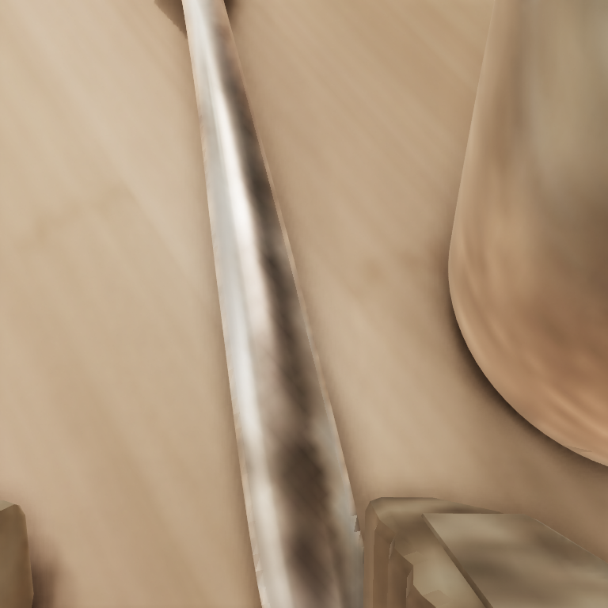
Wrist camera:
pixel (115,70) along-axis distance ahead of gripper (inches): 1.9
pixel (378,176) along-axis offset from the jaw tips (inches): 1.4
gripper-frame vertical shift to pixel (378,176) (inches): up 1.6
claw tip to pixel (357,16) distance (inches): 3.6
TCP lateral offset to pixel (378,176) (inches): right 0.9
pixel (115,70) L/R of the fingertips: left
